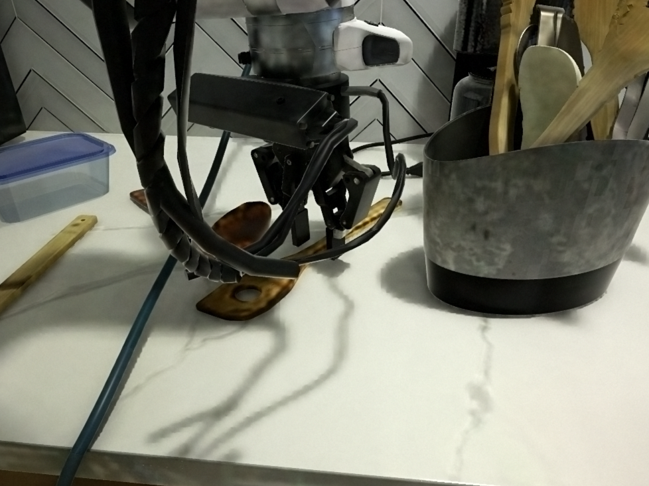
**Question:** What is the direct line distance between the slotted wooden spoon at (613, 65) and the grey utensil holder at (478, 227)?
**Answer:** 140 mm.

**Question:** How do the slotted wooden spoon at (613, 65) and the grey utensil holder at (478, 227) compare, which is closer to the camera?
**Answer:** The slotted wooden spoon.

**Question:** What's the z-distance of the dark blue cord at (89, 430) from the camera?
**Answer:** 302 mm.

**Question:** distance camera the point at (50, 345)
**Answer:** 391 mm.

**Question:** In this picture, how far from the camera is the point at (155, 96)?
**Answer:** 138 mm.

**Question:** Compute the norm of the vector from the dark blue cord at (89, 430) to the point at (624, 73).
**Answer:** 409 mm.

**Question:** Tell me the depth offset from the point at (163, 56) to the point at (216, 300).
**Answer:** 303 mm.

**Question:** is the point at (624, 73) nearer to camera compared to the point at (170, 60)
**Answer:** Yes.

